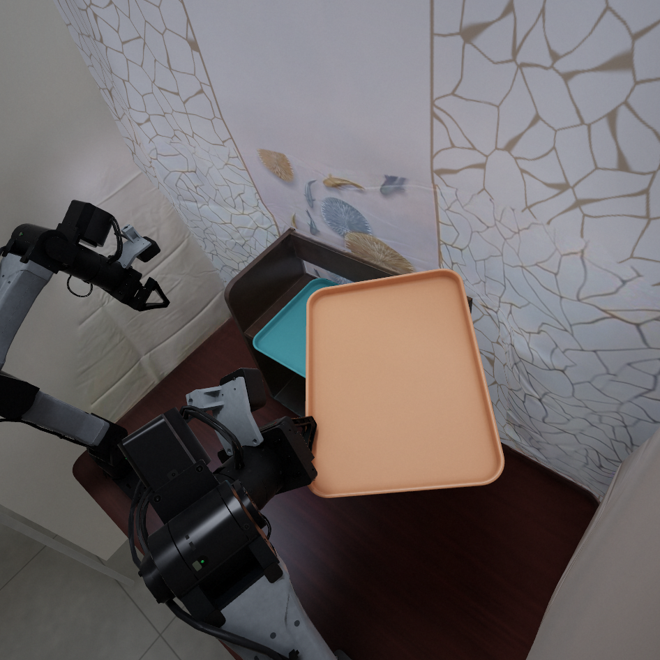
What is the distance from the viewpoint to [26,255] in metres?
0.734

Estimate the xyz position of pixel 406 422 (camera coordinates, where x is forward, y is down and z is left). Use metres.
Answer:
(0.549, 0.107, -0.089)

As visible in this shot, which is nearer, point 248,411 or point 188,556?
point 188,556

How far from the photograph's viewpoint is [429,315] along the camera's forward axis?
0.623m

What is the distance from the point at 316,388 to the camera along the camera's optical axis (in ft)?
1.968

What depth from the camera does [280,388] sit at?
1138 millimetres

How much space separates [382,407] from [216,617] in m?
0.303

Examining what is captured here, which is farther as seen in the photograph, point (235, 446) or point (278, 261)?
point (278, 261)

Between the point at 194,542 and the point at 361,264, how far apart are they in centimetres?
61.2

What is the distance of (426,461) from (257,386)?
0.203 metres

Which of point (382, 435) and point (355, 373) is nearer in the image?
point (382, 435)

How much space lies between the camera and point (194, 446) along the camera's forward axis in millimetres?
409

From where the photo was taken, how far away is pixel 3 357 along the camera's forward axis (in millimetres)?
739

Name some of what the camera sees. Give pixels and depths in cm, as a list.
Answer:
- orange tray (408, 402): 56.2 cm

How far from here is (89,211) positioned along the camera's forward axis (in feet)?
2.692

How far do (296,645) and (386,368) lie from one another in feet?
1.081

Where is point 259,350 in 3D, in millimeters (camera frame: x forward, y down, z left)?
(889, 39, 132)

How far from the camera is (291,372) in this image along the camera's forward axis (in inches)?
45.27
